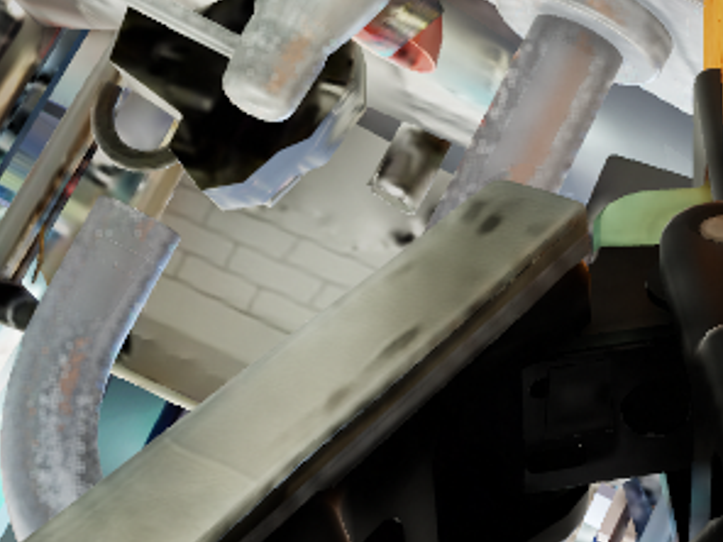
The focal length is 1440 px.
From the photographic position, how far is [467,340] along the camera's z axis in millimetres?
108

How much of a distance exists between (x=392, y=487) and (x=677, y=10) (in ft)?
0.576

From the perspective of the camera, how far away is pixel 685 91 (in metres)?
0.296

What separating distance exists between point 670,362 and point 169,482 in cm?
4.8

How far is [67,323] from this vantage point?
30.8 centimetres

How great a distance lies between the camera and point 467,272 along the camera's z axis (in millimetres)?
112

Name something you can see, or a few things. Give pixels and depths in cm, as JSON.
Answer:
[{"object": "tap spout", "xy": [57, 460], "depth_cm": 29.8}]

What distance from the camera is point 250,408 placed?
0.322ft

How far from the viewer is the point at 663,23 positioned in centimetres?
26.7

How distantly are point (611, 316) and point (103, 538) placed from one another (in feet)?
0.167

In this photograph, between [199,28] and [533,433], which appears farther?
[199,28]

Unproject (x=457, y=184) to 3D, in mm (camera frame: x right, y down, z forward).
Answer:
(18, -16, 270)

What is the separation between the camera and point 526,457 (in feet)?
0.402

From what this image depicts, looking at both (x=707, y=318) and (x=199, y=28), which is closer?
(x=707, y=318)

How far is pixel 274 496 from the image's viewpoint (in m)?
0.093

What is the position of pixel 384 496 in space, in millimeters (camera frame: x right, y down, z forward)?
(2, 16, 104)

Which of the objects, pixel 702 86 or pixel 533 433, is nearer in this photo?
pixel 533 433
